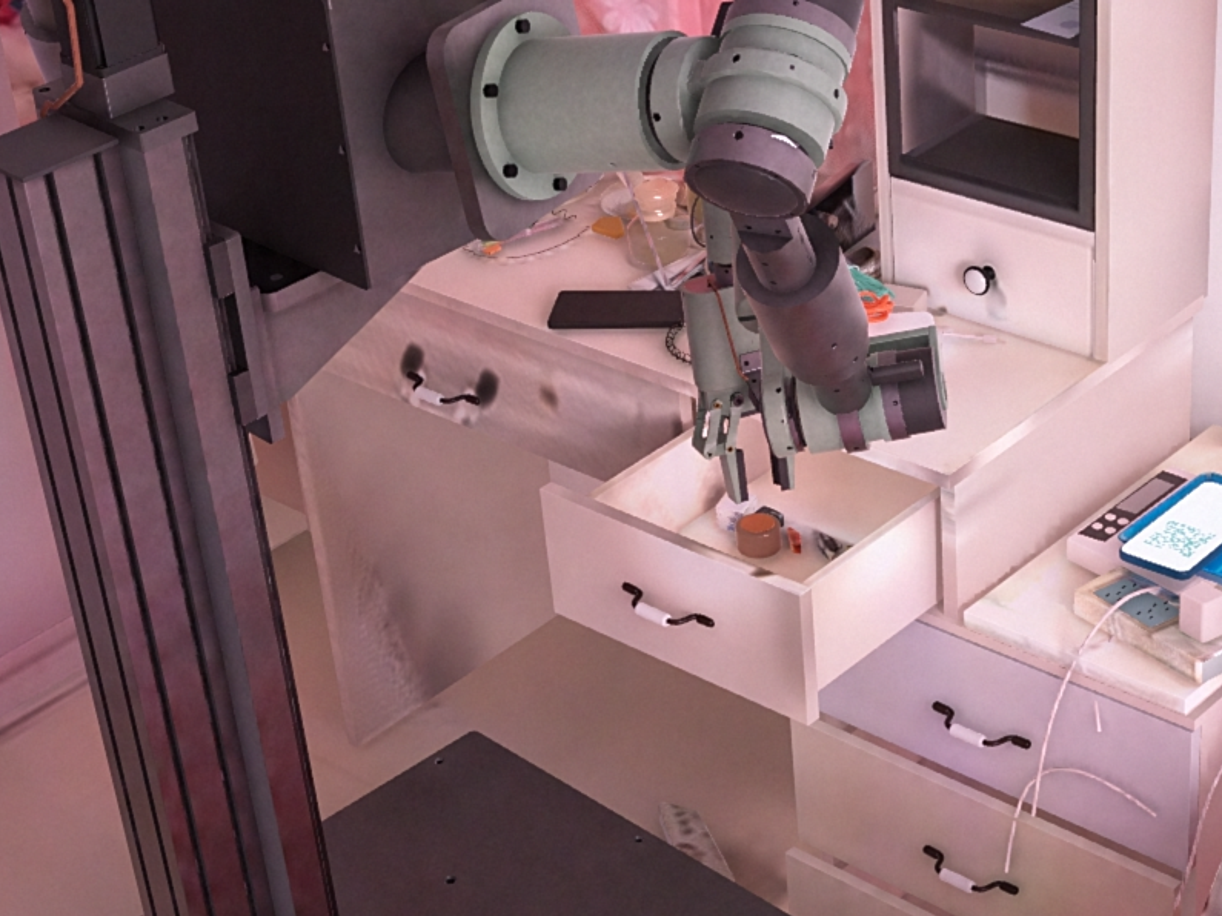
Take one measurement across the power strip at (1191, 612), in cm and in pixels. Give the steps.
Physical size ≈ 8.1 cm
Edge pixels: (1162, 663), (1208, 584)
Apparent size = sqrt((1208 - 1162)^2 + (663 - 584)^2) = 91 px
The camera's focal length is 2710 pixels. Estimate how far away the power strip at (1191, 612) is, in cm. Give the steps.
Depth = focal length * physical size / apparent size = 2710 * 8.1 / 91 = 241.2 cm
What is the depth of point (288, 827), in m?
2.208
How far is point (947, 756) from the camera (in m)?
2.625
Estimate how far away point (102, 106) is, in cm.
190.1
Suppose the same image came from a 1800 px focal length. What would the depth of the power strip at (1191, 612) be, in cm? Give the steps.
Depth = focal length * physical size / apparent size = 1800 * 8.1 / 91 = 160.2 cm
